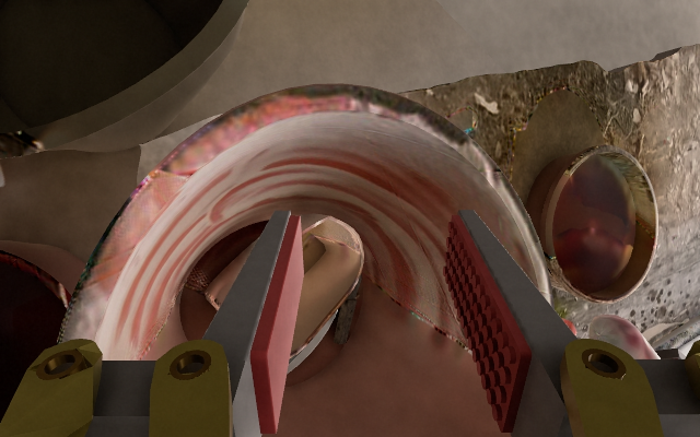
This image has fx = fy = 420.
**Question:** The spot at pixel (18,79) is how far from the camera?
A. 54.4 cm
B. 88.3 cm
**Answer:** B

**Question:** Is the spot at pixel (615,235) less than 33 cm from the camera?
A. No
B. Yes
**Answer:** A

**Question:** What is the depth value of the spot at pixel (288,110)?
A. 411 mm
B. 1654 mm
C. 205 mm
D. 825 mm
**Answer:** C

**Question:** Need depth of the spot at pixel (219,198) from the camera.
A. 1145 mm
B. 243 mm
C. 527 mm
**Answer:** B

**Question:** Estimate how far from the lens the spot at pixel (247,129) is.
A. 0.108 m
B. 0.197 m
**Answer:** B

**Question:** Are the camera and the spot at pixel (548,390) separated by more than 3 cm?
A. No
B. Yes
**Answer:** B

